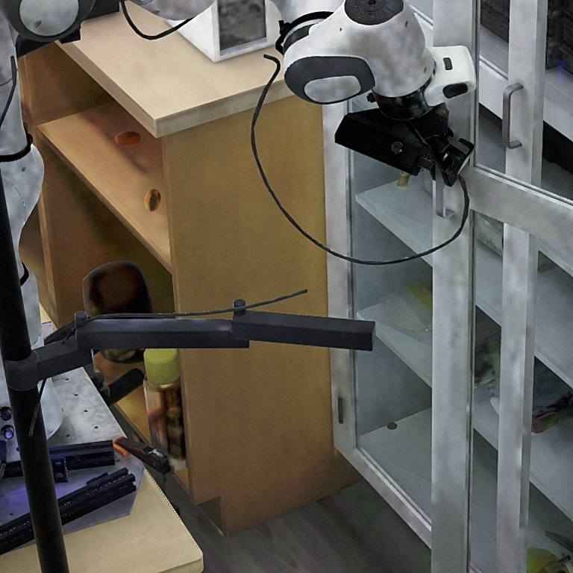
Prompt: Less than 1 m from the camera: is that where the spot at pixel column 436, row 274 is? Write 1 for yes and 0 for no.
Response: 0

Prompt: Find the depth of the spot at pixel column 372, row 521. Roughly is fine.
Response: 4.0 m or so.

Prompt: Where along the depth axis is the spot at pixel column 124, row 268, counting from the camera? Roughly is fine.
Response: Roughly 4.1 m.

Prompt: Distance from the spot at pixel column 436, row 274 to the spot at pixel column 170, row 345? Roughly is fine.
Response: My estimate is 0.7 m.

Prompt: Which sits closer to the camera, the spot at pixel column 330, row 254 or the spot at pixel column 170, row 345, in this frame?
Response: the spot at pixel column 170, row 345

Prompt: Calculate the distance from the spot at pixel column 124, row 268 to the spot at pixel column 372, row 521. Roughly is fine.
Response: ~0.7 m

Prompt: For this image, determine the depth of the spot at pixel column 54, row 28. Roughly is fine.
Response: It's about 2.4 m away.

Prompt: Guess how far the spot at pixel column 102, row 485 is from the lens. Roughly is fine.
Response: Looks like 2.7 m.

